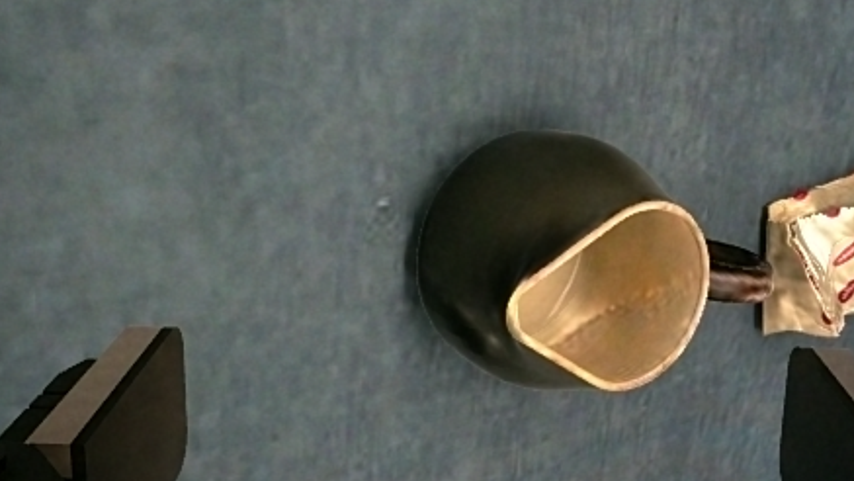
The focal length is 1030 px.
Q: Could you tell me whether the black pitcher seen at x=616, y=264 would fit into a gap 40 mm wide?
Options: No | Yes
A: No
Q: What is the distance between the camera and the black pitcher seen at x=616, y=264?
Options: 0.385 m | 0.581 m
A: 0.385 m
